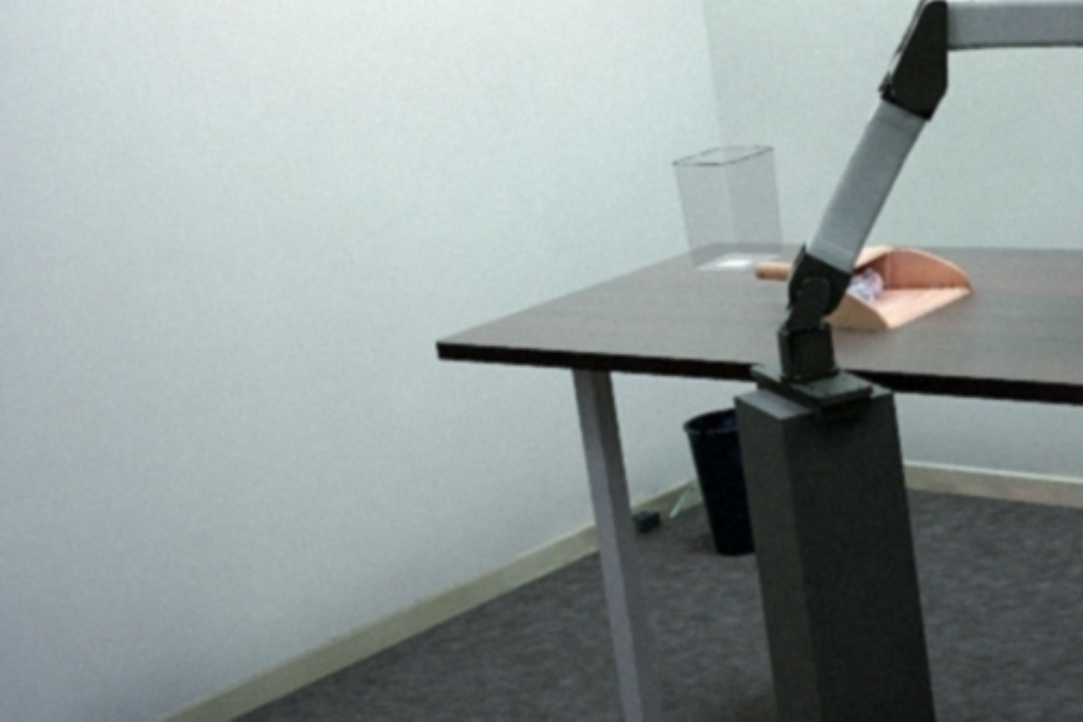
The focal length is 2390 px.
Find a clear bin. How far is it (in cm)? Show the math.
Position in the image: (712, 205)
Edges: (683, 215), (777, 205)
Size in pixels = √((777 - 683)² + (215 - 205)²) = 95 px
Actual size ≈ 13.9 cm
Distance from the camera = focal length · actual size / size in pixels = 2390 · 13.9 / 95 = 349.7 cm
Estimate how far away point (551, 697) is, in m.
3.905
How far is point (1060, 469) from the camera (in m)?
4.504
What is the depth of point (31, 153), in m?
3.726
